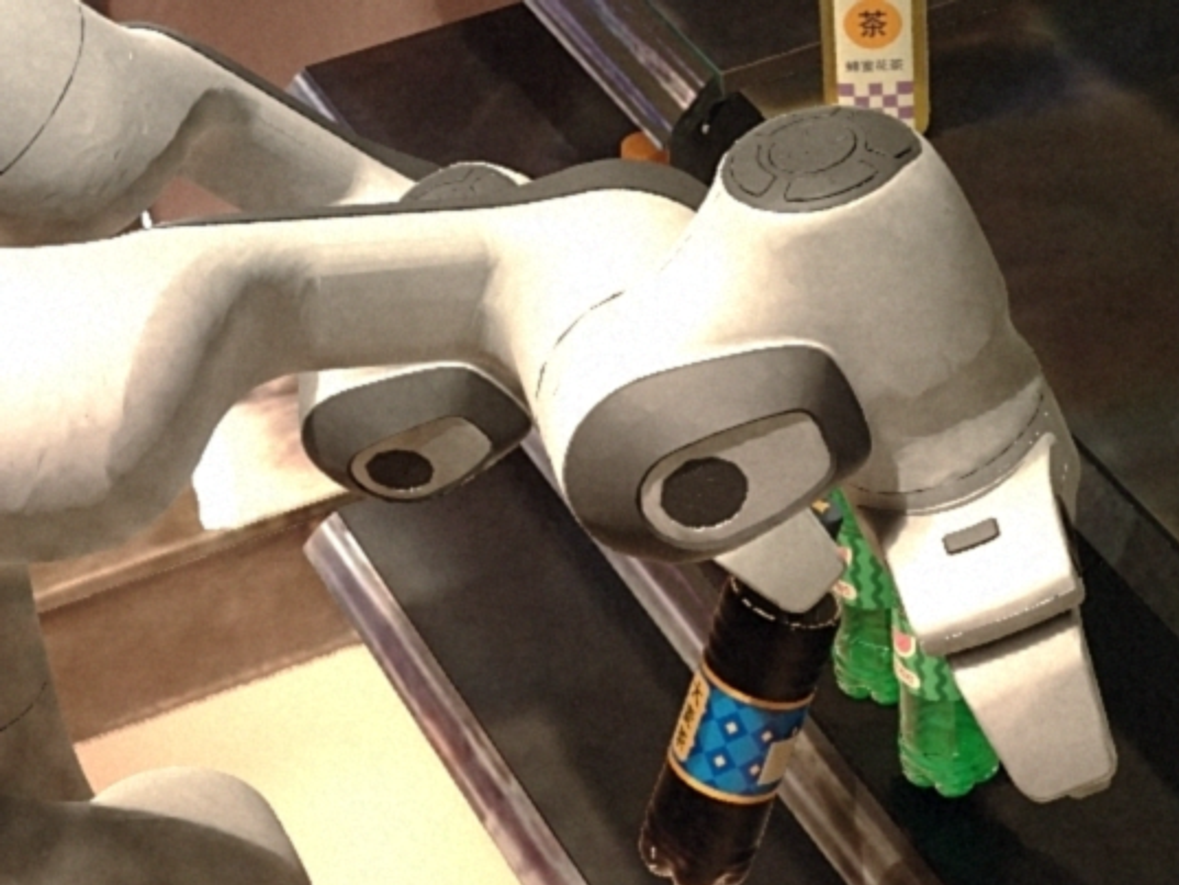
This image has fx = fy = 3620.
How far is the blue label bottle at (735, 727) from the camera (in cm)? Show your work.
Actual size ≈ 6.1 cm
Edge pixels: (683, 709), (793, 748)
Size in pixels = √((793 - 683)² + (748 - 709)²) = 117 px
Depth = focal length × actual size / size in pixels = 3620 × 6.1 / 117 = 188.7 cm
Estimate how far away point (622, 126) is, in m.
2.801
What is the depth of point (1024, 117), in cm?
196.0
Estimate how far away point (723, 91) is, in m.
2.026
